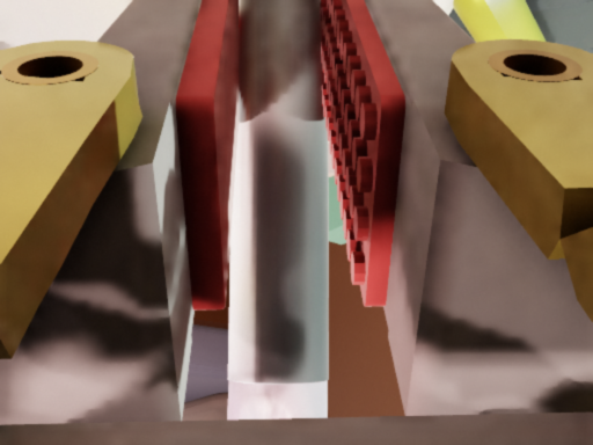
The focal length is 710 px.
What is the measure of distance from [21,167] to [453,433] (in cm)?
2.3

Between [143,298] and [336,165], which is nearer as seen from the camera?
[143,298]

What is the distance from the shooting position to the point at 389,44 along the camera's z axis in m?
0.065

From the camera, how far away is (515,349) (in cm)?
5.3

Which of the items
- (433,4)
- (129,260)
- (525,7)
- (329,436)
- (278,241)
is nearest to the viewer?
(329,436)

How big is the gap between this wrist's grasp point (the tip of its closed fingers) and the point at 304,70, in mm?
9

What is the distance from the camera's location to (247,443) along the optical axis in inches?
1.04

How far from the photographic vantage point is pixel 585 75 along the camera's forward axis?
0.148 feet

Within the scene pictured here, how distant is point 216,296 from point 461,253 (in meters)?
0.026

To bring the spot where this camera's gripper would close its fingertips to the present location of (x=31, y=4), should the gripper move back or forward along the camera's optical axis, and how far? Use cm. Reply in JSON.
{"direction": "forward", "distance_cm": 14.5}

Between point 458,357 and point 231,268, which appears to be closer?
point 458,357

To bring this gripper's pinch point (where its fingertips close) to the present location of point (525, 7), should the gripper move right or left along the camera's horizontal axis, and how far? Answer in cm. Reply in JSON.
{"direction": "right", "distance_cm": 6.8}

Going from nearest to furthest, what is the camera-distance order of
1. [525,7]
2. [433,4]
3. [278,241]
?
[433,4], [278,241], [525,7]

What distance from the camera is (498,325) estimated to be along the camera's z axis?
51 mm

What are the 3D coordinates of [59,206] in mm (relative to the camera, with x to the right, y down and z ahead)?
(-11, -1, 33)

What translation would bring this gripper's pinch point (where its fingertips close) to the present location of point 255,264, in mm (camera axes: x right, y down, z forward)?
(-3, 35, -9)

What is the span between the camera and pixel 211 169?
58 mm

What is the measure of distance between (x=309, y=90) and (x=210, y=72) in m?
0.043

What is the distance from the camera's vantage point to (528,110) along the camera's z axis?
0.132 feet

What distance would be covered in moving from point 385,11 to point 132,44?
0.086ft

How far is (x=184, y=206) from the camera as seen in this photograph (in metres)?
0.060

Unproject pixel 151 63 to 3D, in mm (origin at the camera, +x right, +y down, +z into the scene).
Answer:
(-12, -13, 60)

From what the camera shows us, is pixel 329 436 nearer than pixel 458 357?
Yes

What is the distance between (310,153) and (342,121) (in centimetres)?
2.1

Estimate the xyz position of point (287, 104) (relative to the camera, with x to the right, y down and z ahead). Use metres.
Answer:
(-0.001, -0.017, 0.100)

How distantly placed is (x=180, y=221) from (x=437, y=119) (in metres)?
0.022

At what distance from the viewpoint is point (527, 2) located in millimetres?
213
